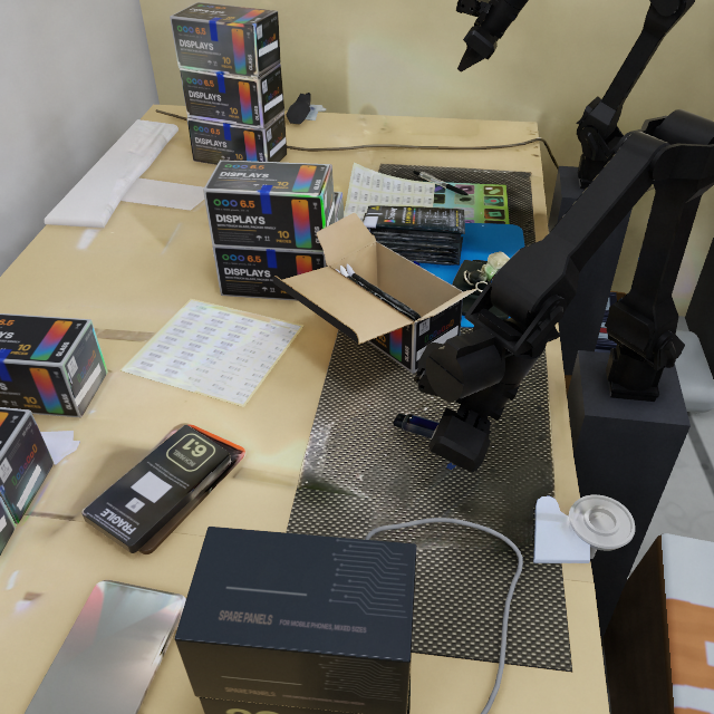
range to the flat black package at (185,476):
903 millimeters
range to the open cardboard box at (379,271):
1195 millimeters
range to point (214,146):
1566 millimeters
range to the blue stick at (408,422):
946 millimeters
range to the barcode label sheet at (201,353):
1116 millimeters
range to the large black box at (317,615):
572 millimeters
